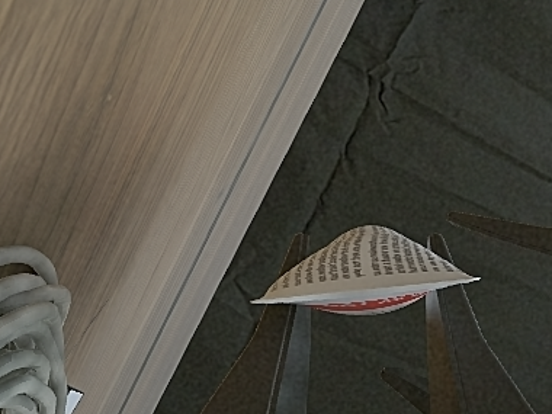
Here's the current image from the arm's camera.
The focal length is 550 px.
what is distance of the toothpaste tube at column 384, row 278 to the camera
0.089 meters

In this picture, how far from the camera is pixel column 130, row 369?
0.484 meters

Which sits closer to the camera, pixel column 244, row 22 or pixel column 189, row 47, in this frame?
Pixel column 189, row 47

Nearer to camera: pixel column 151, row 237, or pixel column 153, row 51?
Pixel column 153, row 51

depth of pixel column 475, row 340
0.096 meters

